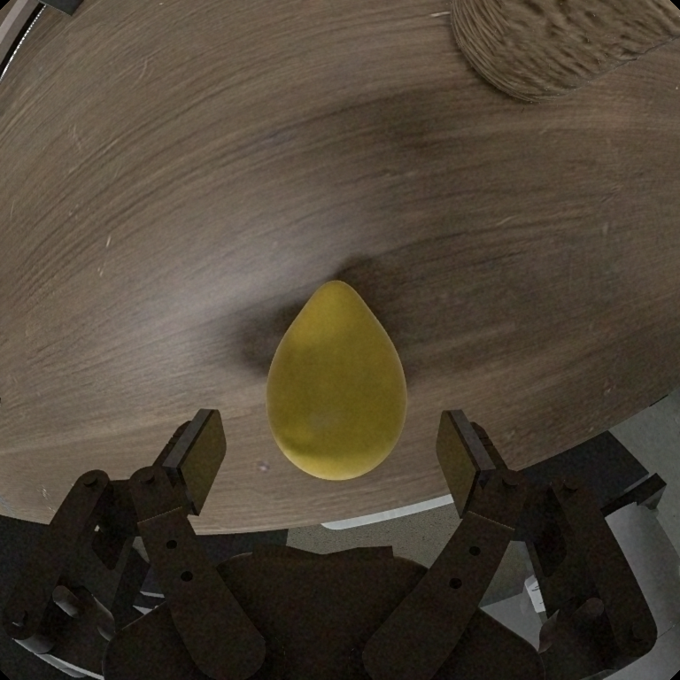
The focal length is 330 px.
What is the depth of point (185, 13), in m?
0.10
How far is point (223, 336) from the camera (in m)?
0.16
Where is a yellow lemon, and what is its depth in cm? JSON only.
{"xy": [329, 413], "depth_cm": 10.7}
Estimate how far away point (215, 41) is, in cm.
10.4
